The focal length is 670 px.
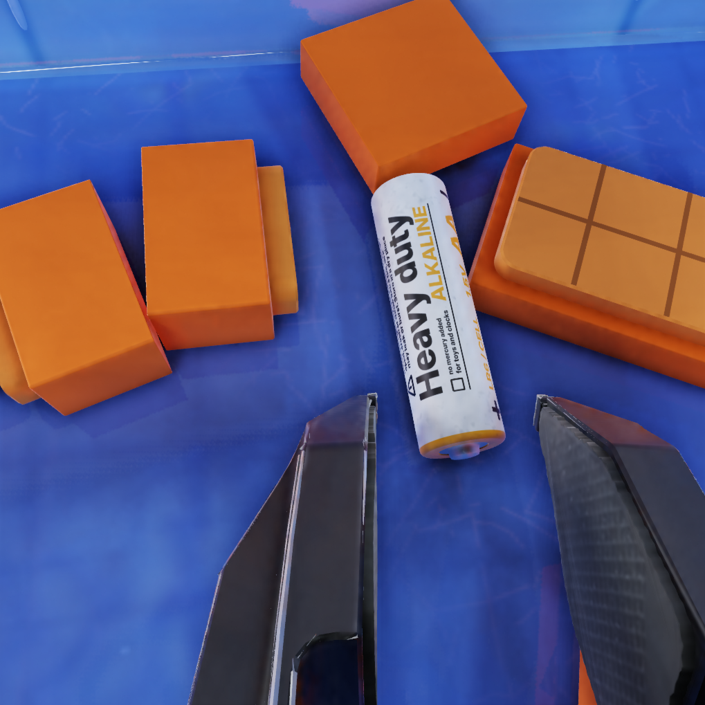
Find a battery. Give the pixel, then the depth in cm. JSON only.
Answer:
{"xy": [462, 367], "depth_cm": 10.7}

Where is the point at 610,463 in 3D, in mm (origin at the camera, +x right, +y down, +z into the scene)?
(28, 12, 73)

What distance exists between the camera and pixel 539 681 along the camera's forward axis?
104 mm

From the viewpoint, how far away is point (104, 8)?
13.0 cm

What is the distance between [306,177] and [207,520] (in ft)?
0.224

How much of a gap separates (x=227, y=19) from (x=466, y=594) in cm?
11.7

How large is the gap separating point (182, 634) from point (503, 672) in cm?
5.0

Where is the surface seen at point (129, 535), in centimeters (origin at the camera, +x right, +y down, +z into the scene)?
(-3.6, 2.9, 10.8)

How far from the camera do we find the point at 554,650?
106mm

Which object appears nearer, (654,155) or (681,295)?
(681,295)

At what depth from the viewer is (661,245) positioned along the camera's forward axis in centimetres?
11.7

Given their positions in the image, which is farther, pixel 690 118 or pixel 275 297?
pixel 690 118

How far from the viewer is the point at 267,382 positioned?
0.389ft

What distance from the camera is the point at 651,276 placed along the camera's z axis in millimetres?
114

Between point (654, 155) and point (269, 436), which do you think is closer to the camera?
point (269, 436)

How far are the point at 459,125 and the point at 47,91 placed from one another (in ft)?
0.275

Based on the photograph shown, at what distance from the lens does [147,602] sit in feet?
0.344

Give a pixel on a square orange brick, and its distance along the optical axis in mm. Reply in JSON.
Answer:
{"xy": [432, 80], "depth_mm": 127}

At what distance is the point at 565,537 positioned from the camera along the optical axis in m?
0.089
